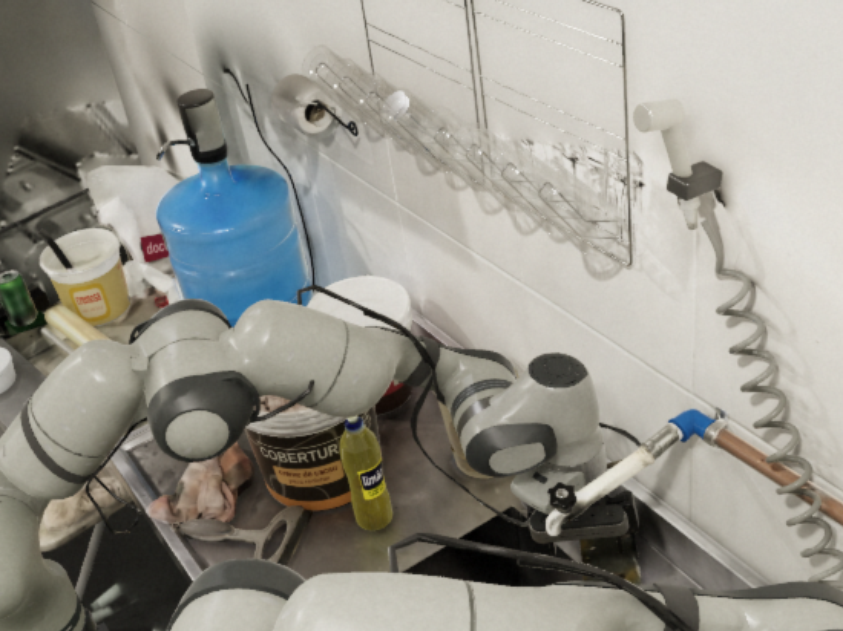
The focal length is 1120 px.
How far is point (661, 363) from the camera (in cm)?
143.3
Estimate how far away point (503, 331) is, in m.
1.77
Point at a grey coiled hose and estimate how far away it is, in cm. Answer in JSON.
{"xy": [753, 386], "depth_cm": 121.7}
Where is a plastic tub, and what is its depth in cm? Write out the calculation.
Position in the image: (97, 273)
Edge pixels: (52, 280), (122, 267)
Apparent span = sqrt((122 - 52)^2 + (280 - 267)^2) = 71 px
Actual span: about 15.6 cm
Distance from the camera = focal length * actual span / apparent span = 1120 * 15.6 / 71 = 246.1 cm
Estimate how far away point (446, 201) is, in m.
1.75
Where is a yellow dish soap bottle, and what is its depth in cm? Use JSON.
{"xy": [364, 469], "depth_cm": 166.9}
